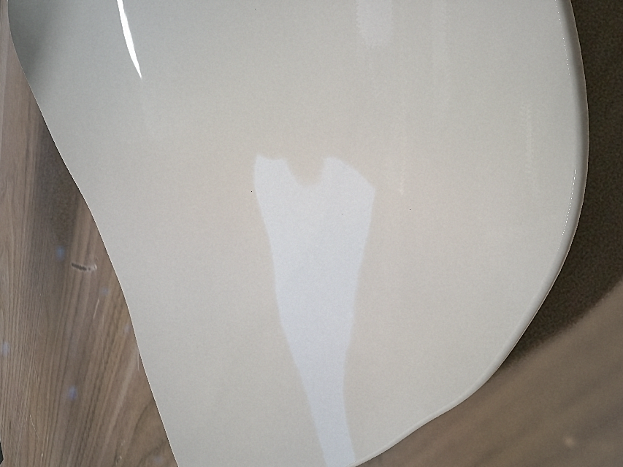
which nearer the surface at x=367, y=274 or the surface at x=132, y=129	surface at x=367, y=274
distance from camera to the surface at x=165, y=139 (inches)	10.2
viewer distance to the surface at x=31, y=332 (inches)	20.3
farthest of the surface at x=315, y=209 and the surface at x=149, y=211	surface at x=149, y=211
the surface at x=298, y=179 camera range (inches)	7.9
